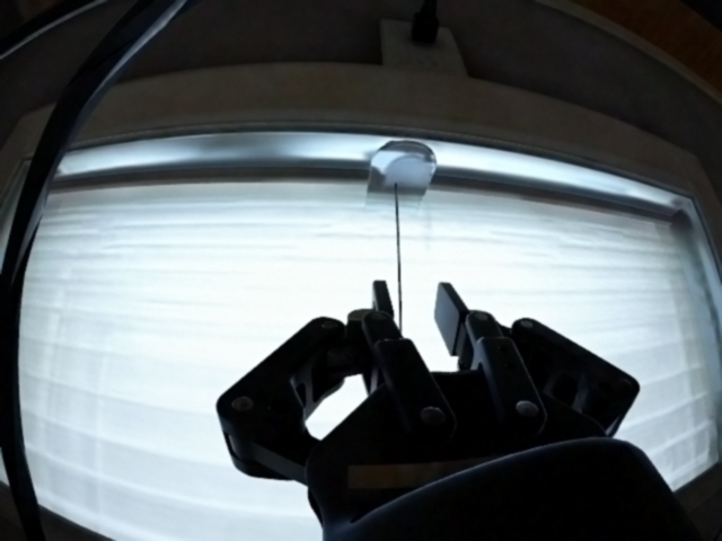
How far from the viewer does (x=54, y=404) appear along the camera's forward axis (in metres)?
0.153

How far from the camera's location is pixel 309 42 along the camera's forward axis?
0.275m

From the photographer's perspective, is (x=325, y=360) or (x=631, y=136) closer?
(x=325, y=360)

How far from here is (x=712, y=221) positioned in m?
0.220

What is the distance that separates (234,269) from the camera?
0.211 metres

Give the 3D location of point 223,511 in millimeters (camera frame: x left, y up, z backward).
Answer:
(77, -135, -145)

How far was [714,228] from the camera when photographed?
0.217 meters

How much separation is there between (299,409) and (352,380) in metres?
0.111

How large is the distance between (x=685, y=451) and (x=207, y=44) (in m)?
0.601

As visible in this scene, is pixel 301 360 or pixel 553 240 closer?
pixel 301 360

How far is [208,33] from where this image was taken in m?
0.282

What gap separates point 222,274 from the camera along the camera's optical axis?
0.209 metres

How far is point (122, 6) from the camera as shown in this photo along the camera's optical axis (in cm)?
34.0

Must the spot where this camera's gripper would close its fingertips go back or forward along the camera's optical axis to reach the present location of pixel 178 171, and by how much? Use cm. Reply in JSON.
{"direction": "forward", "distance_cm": 5.7}

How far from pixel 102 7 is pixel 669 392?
960 millimetres

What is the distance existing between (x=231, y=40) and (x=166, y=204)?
7.67 inches

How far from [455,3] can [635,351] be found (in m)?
0.466

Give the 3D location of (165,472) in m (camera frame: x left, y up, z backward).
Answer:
(0.114, -0.118, -0.149)

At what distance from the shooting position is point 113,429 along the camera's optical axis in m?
0.154

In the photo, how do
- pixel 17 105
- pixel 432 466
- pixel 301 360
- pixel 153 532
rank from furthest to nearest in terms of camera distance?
pixel 17 105 → pixel 153 532 → pixel 301 360 → pixel 432 466

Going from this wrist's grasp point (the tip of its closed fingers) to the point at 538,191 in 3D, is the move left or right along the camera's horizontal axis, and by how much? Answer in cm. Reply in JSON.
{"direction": "right", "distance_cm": 12.3}

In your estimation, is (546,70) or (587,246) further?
(546,70)

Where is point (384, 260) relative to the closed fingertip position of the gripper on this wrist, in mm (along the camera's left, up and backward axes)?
(10, 21, -48)

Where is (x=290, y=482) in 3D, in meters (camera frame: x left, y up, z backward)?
(0.039, -0.117, -0.157)

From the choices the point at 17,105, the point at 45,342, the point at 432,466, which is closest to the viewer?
the point at 432,466

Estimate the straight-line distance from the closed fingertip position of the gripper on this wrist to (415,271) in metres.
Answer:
0.050

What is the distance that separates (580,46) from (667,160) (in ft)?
0.809
